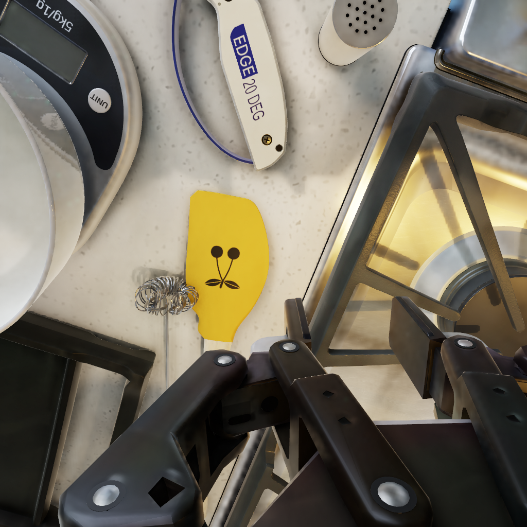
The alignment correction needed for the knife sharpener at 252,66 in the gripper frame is 4 cm to the left and 11 cm up.
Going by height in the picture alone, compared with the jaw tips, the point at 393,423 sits lower.
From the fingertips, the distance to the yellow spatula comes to 15 cm.
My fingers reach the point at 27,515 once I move 26 cm to the left, 28 cm down and 16 cm forward.
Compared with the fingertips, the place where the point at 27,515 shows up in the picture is lower.
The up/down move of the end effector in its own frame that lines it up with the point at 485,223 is 2 cm up.
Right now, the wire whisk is 17 cm from the gripper tips.
